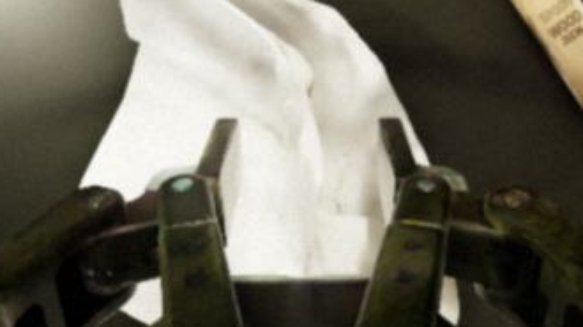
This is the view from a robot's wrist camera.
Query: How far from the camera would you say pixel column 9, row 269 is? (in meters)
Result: 0.111 m
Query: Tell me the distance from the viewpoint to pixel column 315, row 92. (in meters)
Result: 0.189 m
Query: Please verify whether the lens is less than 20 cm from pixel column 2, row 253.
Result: Yes
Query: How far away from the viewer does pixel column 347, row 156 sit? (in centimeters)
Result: 21.5 cm
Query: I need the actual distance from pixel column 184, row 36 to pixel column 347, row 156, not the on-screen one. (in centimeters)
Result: 7.9 cm
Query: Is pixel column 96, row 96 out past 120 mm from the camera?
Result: Yes
